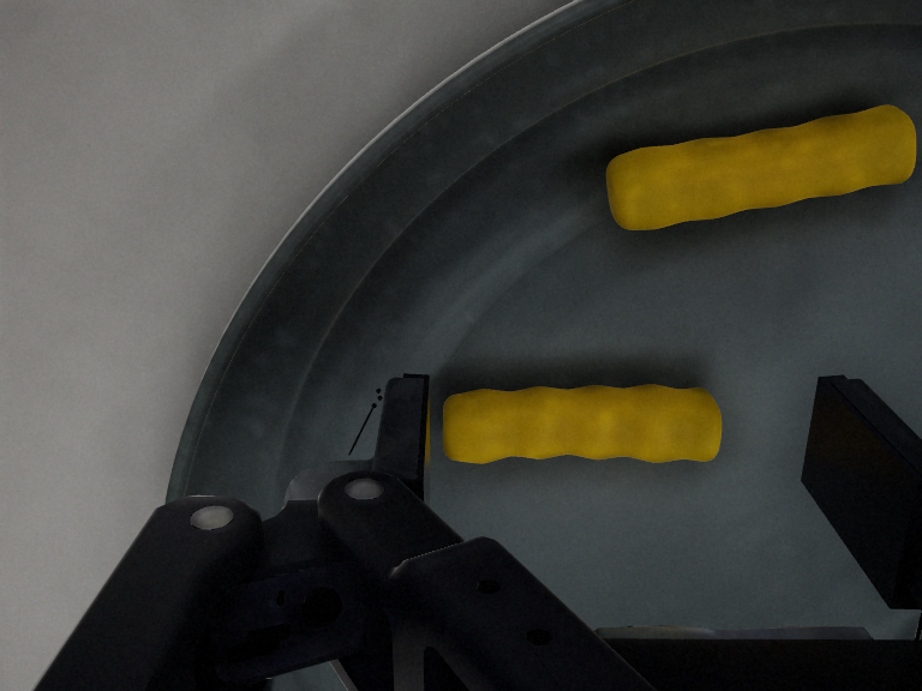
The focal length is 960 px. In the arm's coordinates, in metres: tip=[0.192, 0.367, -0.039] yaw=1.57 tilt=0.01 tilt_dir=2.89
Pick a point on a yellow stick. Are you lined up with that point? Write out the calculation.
Yellow stick: pixel (641, 413)
Spot straight below the gripper: (599, 371)
Error right in the picture ≈ 0.007 m
Error up in the picture ≈ -0.004 m
Picture right, in the arm's axes = (cos(yaw), sin(yaw)) = (cos(1.57), sin(1.57)) = (0.001, 1.000)
Picture up, in the arm's axes = (-sin(yaw), cos(yaw)) = (-1.000, 0.001)
Move = error right · picture right + error up · picture up = 0.007 · (0.001, 1.000) + (-0.004) · (-1.000, 0.001) = (0.004, 0.007) m
Target = tip + move = (0.192, 0.367) + (0.004, 0.007) = (0.196, 0.374) m
Distance to move = √(0.004² + 0.007²) = 0.008 m
Lined up (within 0.02 m)? 0.008 < 0.02, so yes
